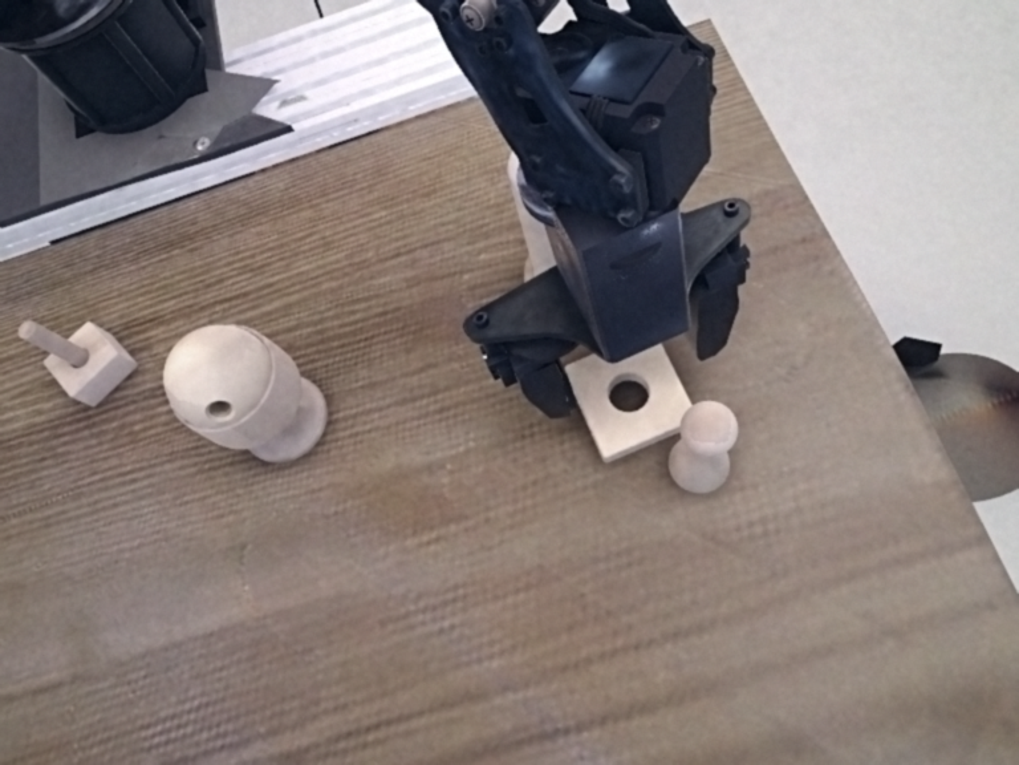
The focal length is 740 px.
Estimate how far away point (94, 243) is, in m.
0.408
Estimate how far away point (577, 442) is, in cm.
32.2
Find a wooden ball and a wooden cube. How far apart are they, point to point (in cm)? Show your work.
Wooden ball: at (203, 395), depth ≈ 27.8 cm
Wooden cube: at (101, 371), depth ≈ 35.8 cm
Difference across the image ≈ 8.4 cm
Depth difference = 35.8 - 27.8 = 8.0 cm
Total distance = sqrt(difference across the image^2 + depth difference^2) = sqrt(8.4^2 + 8.0^2) = 11.6 cm
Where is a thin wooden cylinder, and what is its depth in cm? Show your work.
Location: (33, 332)
Edge pixels: (19, 325), (87, 361)
Span in pixels = sqrt((87 - 19)^2 + (361 - 325)^2) = 77 px
Actual span ≈ 3.5 cm
Distance = focal length * actual span / span in pixels = 740 * 3.5 / 77 = 33.6 cm
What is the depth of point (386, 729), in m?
0.295
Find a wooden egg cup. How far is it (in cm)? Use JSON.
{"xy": [297, 430], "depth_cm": 33.8}
